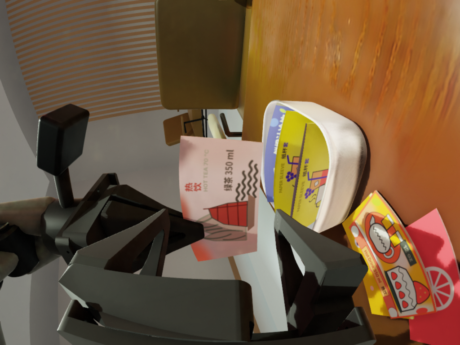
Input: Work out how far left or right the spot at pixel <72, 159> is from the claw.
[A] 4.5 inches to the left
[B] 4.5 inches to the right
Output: A
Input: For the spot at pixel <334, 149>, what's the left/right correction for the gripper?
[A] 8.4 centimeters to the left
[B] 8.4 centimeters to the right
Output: B
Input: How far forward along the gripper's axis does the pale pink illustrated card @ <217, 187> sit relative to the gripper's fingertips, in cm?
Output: 2.2 centimeters
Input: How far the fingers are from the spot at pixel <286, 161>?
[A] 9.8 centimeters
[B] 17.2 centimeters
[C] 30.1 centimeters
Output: A
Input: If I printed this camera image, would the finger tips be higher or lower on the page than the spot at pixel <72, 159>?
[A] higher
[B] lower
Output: B
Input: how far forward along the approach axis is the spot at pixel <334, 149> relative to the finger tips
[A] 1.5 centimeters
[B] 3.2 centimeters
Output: B
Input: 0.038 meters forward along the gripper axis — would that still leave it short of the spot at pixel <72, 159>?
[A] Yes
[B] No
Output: B
